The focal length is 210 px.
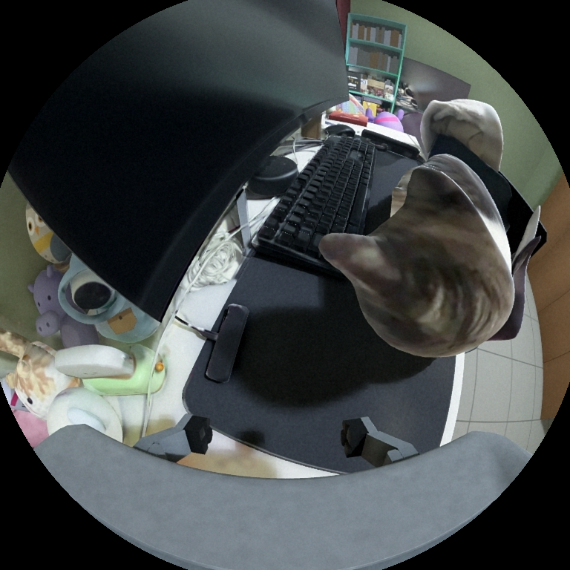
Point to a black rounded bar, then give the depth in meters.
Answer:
(224,354), 0.202 meters

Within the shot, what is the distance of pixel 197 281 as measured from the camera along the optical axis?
25.8 centimetres

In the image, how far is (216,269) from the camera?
0.842ft

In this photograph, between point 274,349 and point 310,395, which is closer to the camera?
point 310,395

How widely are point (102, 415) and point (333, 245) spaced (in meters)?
0.273

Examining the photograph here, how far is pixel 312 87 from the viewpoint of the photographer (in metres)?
0.260

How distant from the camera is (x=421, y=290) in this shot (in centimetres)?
7.9

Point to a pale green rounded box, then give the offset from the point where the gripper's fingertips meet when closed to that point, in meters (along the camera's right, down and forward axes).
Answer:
(127, 373), offset (-0.153, 0.006, 0.054)

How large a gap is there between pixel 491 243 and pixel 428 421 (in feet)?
0.689

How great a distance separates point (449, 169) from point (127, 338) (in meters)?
0.433

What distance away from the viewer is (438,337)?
0.265 feet

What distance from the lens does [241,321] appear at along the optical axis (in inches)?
8.70

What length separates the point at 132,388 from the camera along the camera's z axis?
153 millimetres

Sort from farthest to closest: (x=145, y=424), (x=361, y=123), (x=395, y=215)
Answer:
(x=361, y=123), (x=145, y=424), (x=395, y=215)

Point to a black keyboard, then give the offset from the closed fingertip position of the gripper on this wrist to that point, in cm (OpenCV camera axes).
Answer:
[335,191], offset (8.6, -23.4, 20.7)

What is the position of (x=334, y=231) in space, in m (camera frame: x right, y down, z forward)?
(0.065, -0.071, 0.262)

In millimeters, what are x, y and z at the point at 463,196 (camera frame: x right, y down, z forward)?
(89, -44, 69)

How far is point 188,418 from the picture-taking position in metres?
0.090

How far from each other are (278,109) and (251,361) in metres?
0.304

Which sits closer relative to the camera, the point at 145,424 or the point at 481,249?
the point at 481,249
